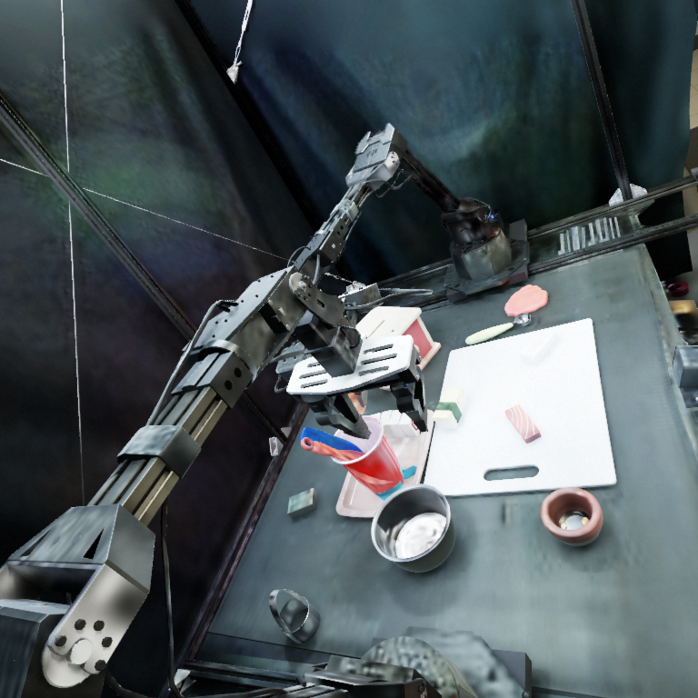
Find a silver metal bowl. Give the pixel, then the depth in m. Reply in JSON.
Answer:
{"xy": [414, 524], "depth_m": 0.725}

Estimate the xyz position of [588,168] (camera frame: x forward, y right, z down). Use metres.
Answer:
(1.119, 0.558, -0.420)

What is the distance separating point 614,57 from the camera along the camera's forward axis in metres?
0.973

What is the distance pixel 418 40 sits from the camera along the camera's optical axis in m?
1.045

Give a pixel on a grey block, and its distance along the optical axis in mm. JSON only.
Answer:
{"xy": [302, 507], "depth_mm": 856}

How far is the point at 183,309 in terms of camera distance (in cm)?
91.3

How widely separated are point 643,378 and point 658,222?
0.625 m

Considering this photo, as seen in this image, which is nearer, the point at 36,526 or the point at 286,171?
the point at 36,526

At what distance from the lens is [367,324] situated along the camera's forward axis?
3.492 ft

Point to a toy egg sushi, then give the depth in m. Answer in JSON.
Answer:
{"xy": [450, 403], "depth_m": 0.830}

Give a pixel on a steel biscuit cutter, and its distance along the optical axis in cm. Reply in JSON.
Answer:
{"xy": [295, 603], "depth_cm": 70.1}

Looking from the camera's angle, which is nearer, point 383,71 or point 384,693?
point 384,693

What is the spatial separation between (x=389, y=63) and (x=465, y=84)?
0.182 meters

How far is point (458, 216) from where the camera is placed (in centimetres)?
106.5

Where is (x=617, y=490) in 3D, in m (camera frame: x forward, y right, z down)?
(0.612, 0.342, 0.180)

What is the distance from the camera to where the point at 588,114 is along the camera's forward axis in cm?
104.0

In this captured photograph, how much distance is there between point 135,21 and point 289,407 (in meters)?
0.871

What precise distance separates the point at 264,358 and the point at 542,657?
44.2 centimetres

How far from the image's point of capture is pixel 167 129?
98.9 centimetres

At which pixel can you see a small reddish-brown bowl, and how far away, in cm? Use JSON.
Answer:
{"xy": [564, 514], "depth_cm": 61.3}

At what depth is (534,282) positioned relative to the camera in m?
1.064

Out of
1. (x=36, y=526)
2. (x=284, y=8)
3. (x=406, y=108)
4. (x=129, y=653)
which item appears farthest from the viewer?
(x=406, y=108)

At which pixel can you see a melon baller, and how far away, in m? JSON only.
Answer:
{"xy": [524, 318], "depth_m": 0.971}
